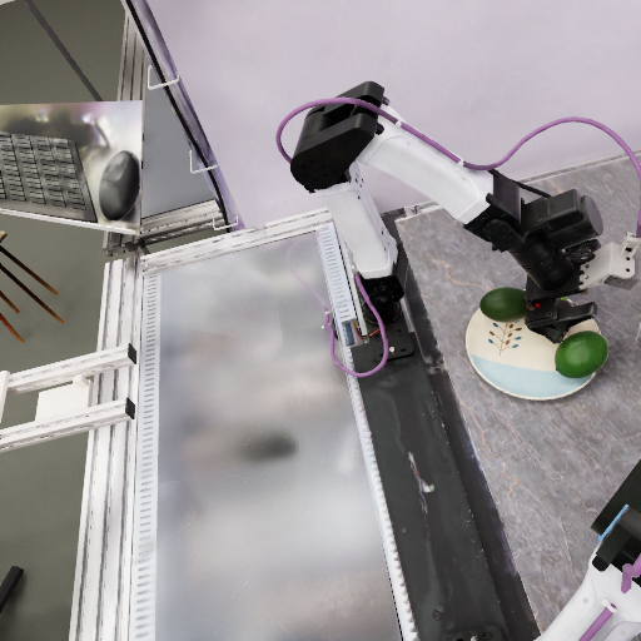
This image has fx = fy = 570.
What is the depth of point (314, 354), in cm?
99.9
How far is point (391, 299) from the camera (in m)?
0.91
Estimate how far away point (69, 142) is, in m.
0.84
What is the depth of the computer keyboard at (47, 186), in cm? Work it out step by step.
Physical span: about 12.1 cm
Opposite edges: (44, 215), (54, 137)
Apparent span = sqrt((54 - 44)^2 + (215 - 137)^2) = 79 px
Distance = focal length * physical span / apparent span = 570 * 12.1 / 79 = 87.3 cm
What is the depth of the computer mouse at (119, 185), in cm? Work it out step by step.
Physical span: about 5.5 cm
Opposite edges: (99, 185), (139, 185)
Apparent span = 139 - 99 = 40 px
Distance = focal length * physical span / apparent span = 570 * 5.5 / 40 = 78.4 cm
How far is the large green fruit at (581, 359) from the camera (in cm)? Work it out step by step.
Physical span: about 6.8 cm
Opposite edges: (581, 332), (581, 377)
Apparent span = 377 - 332 = 45 px
Distance = focal length * physical span / apparent span = 570 * 6.8 / 45 = 86.1 cm
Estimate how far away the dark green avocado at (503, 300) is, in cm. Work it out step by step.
Physical span: about 5.8 cm
Opposite edges: (503, 287), (503, 322)
Apparent span = 322 - 287 = 35 px
Distance = focal length * physical span / apparent span = 570 * 5.8 / 35 = 94.5 cm
